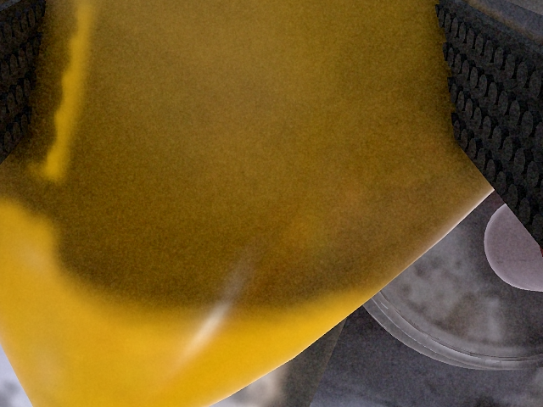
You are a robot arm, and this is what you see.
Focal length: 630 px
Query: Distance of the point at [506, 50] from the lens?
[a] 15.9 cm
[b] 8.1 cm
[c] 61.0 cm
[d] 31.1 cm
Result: [b] 8.1 cm
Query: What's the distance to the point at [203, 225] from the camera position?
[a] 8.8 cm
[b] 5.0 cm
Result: [a] 8.8 cm
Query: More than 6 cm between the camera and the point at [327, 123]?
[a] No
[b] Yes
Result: [b] Yes
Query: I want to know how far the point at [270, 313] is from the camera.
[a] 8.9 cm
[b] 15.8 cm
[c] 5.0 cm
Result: [a] 8.9 cm
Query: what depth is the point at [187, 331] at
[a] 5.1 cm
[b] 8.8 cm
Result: [b] 8.8 cm
